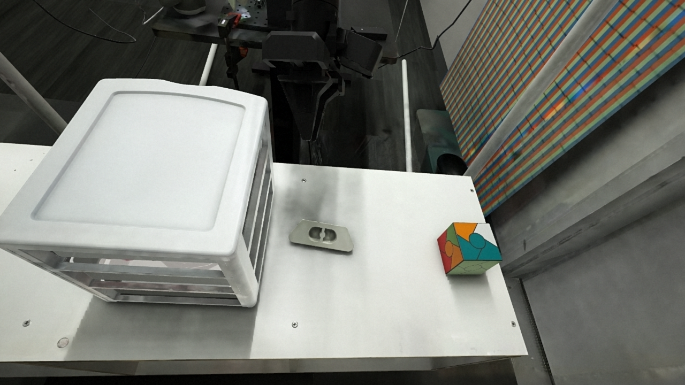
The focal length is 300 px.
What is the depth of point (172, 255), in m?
0.24
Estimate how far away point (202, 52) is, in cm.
189.4
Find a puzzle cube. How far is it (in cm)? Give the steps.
Location: (466, 251)
Endpoints: (441, 254), (495, 241)
Span in pixels = √((495 - 441)² + (254 - 241)²) = 56 px
True span ≈ 7.8 cm
Distance from the camera = focal length × true span / span in pixels = 300 × 7.8 / 56 = 41.8 cm
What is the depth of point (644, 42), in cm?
73.3
